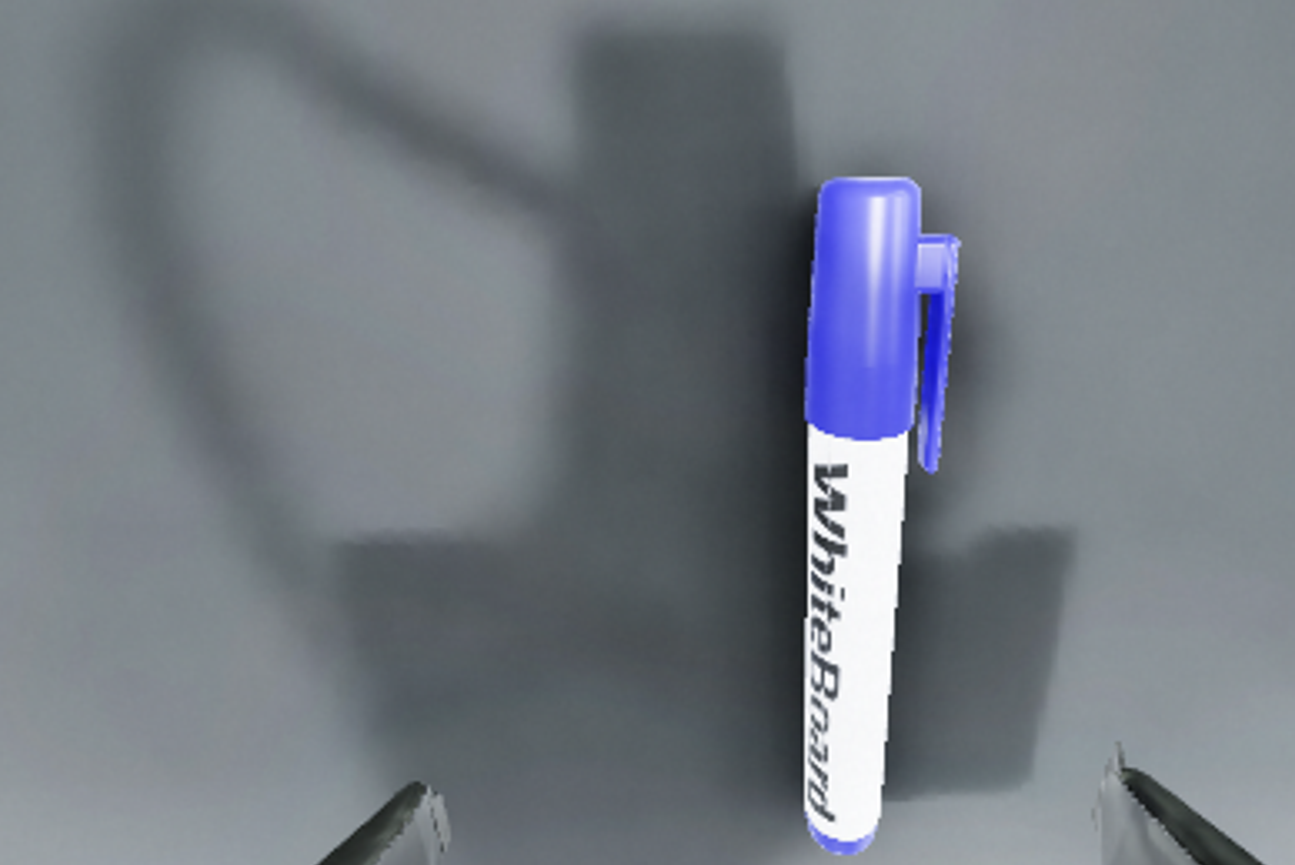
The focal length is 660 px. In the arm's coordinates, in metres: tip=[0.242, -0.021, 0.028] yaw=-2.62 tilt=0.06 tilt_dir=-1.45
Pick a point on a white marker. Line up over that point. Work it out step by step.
White marker: at (869, 532)
Where the gripper would land: (759, 608)
Gap right in the image ≈ 0.018 m
Gap up in the image ≈ 0.028 m
Image right, in the arm's axes = (cos(yaw), sin(yaw)) = (cos(-2.62), sin(-2.62)) = (-0.867, -0.498)
Image up, in the arm's axes = (-sin(yaw), cos(yaw)) = (0.498, -0.867)
Move = gap right · image right + gap up · image up = 0.018 · (-0.867, -0.498) + 0.028 · (0.498, -0.867) = (-0.002, -0.033) m
Target = tip + move = (0.242, -0.021) + (-0.002, -0.033) = (0.240, -0.054) m
Length of the move = √((-0.002)² + (-0.033)²) = 0.033 m
Lined up before the move (within 0.02 m)? 0.033 ≥ 0.02, so no
